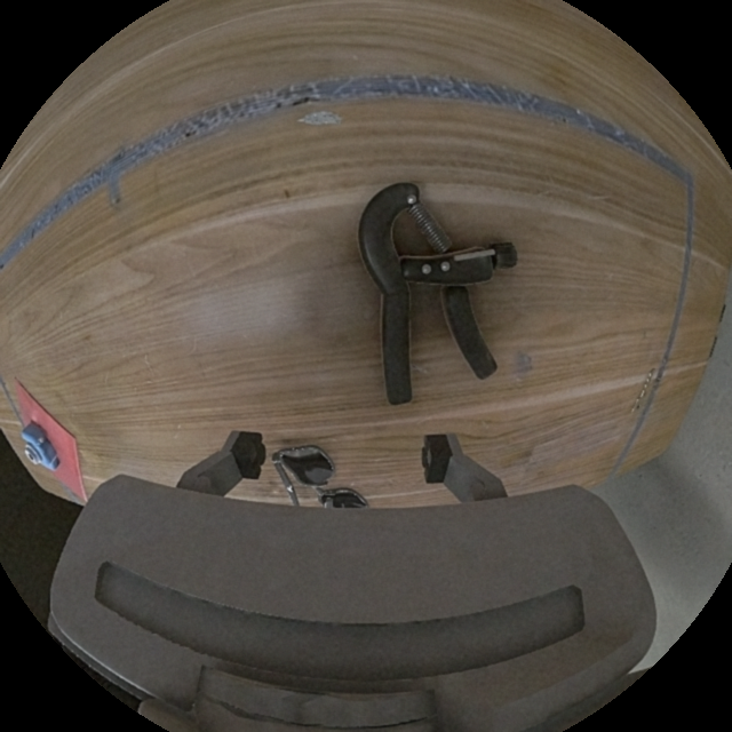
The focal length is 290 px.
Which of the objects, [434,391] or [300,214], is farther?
[434,391]

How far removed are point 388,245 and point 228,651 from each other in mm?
189

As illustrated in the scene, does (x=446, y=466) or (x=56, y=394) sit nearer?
(x=446, y=466)

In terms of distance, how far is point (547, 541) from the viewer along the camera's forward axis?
0.207 ft

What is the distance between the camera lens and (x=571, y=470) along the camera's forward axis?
1.018 ft

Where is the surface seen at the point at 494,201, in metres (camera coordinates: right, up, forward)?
(0.089, 0.113, 0.161)

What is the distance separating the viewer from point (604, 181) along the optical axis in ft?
0.475

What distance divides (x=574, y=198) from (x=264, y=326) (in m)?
0.262

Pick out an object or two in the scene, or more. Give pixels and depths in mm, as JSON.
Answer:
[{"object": "flat red rectangle", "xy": [64, 470], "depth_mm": 275}, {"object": "glasses", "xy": [309, 456], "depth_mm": 252}, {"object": "black grip trainer", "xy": [395, 198], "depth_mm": 143}]

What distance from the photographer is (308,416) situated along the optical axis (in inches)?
9.28

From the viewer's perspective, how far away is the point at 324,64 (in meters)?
0.110

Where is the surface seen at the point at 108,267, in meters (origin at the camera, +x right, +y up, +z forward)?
(-0.215, 0.082, 0.159)

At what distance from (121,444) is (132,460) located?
27 millimetres

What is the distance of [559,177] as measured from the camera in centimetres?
14.9

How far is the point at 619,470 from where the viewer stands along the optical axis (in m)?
0.340

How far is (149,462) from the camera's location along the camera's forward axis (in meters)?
0.262

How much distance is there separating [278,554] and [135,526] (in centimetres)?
5.3

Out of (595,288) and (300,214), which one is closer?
(300,214)
